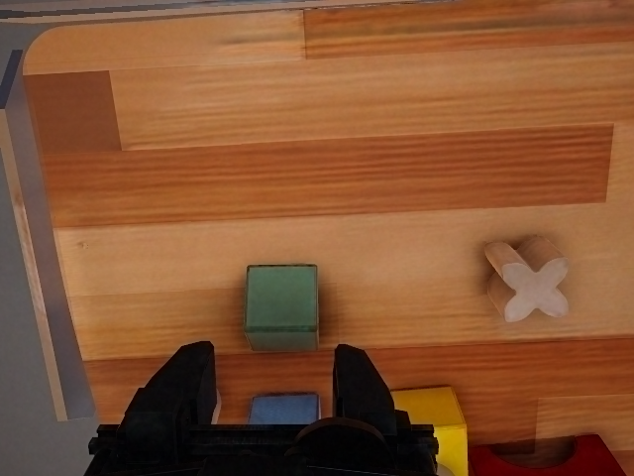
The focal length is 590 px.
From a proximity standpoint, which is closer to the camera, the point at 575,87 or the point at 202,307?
the point at 575,87

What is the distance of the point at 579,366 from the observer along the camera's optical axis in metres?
0.26

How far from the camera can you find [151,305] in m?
0.25

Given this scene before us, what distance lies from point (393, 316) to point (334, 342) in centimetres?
2.8

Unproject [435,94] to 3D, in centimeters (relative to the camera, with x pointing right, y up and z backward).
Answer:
(4.5, 5.4, -22.2)

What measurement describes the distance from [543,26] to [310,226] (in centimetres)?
11.5

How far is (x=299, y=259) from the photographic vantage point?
0.24 m

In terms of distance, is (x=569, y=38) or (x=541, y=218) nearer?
(x=569, y=38)

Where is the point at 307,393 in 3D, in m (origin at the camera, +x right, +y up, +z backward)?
(-0.004, -0.070, -0.265)

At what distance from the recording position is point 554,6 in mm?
212

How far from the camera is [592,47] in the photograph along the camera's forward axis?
21.6 cm

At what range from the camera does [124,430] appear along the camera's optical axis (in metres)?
0.17

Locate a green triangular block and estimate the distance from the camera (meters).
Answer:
(279,311), 0.235 meters

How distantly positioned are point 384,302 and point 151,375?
0.358 feet

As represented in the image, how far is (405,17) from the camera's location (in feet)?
0.70

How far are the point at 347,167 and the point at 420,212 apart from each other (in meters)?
0.04

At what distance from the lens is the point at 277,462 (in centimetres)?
14.8
